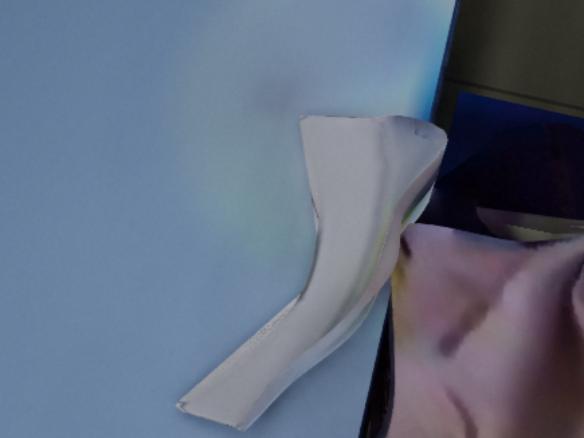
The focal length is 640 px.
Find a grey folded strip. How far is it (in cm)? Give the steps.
Position in the image: (348, 268)
Endpoints: (249, 427), (383, 115)
Apparent span = √((383 − 249)² + (427 − 115)²) = 340 px
Physical span ≈ 22.6 cm
Distance = focal length × physical span / apparent span = 640 × 22.6 / 340 = 42.5 cm
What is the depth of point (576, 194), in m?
0.604
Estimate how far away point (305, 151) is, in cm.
48.0
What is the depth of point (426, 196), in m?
0.424
